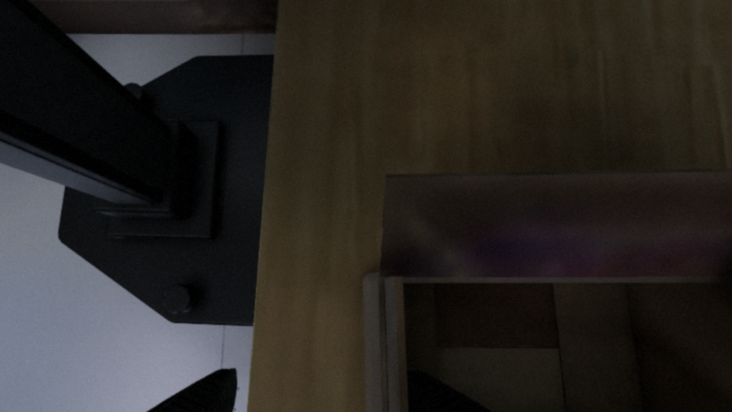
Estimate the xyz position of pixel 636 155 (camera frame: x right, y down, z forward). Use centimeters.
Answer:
(18.8, -3.5, 30.0)

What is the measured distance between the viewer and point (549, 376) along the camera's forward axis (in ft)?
0.851

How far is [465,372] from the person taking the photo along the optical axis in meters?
0.255

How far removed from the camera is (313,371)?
0.250 metres

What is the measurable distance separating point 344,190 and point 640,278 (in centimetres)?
17.5

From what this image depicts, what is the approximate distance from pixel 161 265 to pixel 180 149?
0.788 feet

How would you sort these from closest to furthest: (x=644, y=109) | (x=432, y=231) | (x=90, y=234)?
(x=432, y=231) < (x=644, y=109) < (x=90, y=234)

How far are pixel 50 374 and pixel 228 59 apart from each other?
0.971 meters

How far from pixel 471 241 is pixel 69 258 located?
1216mm

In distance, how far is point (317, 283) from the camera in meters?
0.262

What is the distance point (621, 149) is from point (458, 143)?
115 millimetres

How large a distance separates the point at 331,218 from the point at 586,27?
24.8cm

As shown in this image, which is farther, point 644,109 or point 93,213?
point 93,213

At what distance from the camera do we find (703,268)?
0.161 m

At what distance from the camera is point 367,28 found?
12.12 inches

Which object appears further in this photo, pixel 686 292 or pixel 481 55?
pixel 481 55

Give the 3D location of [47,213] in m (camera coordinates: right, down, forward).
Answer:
(-0.958, 0.023, 0.966)

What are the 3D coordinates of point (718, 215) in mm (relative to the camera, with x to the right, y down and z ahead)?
(118, 4, 148)

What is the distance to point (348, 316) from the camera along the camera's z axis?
0.259m

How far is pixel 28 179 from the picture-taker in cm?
98.1

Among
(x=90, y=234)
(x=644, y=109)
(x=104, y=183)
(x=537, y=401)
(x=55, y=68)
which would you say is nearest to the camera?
(x=537, y=401)

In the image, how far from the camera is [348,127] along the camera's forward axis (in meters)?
0.289

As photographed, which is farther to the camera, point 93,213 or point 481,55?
point 93,213
